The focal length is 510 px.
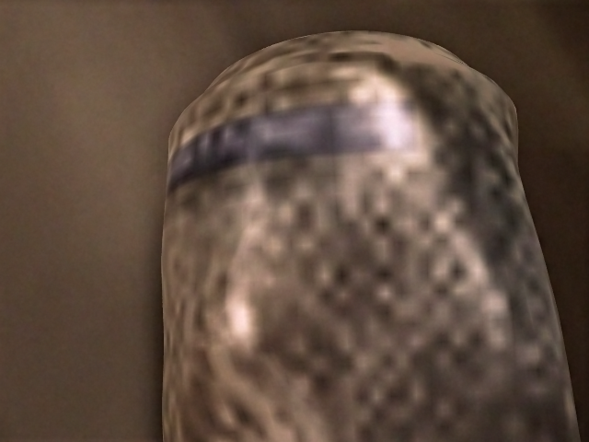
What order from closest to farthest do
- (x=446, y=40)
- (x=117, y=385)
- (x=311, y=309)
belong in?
(x=311, y=309)
(x=117, y=385)
(x=446, y=40)

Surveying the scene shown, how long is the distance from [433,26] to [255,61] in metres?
0.074

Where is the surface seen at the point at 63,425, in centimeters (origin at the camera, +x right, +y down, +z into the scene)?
(-3.9, 3.4, 8.6)

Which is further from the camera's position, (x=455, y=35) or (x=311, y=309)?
(x=455, y=35)

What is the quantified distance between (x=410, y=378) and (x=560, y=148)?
8.9cm

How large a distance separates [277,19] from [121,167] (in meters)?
0.047

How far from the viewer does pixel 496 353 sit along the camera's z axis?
0.052 metres

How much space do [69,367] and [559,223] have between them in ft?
0.339

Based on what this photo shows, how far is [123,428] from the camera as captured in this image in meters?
0.088

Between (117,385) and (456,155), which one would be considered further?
(117,385)

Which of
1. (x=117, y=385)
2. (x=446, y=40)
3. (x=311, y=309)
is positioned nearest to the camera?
(x=311, y=309)

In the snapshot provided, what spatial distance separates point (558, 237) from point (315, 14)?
0.073 metres

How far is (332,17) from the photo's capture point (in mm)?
116

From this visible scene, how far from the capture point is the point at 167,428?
0.061 meters

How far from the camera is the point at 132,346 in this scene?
0.091 meters

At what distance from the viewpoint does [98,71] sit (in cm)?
10.2

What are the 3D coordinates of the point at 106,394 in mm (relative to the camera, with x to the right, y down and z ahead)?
(-32, 30, 89)

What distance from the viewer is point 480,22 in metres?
0.123

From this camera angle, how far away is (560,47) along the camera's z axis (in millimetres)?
126

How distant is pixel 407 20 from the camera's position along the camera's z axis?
119 mm

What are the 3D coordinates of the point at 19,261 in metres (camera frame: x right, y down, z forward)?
(-0.049, 0.007, 0.091)

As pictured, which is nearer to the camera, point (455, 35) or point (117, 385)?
point (117, 385)

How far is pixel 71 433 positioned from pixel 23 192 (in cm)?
4.3
